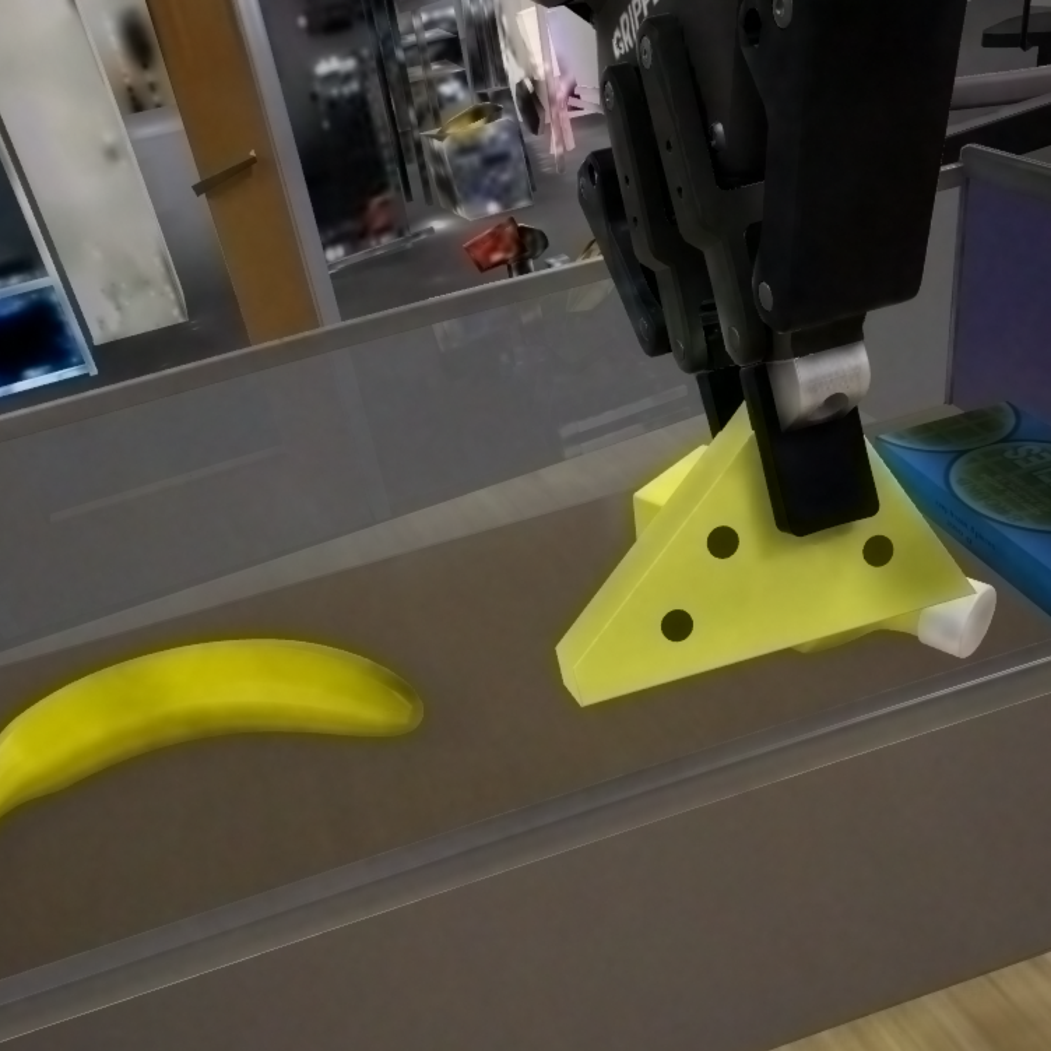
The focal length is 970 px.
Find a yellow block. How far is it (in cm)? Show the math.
Pixel: (684, 591)
Opposite edges: (713, 440), (774, 651)
Size in the image = √((774 − 713)² + (651 − 440)²) = 220 px
True size ≈ 4.9 cm
Distance from the camera = focal length × true size / size in the image = 970 × 4.9 / 220 = 21.6 cm
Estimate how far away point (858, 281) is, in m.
0.171
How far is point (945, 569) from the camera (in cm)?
21.7
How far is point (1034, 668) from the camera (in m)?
0.189
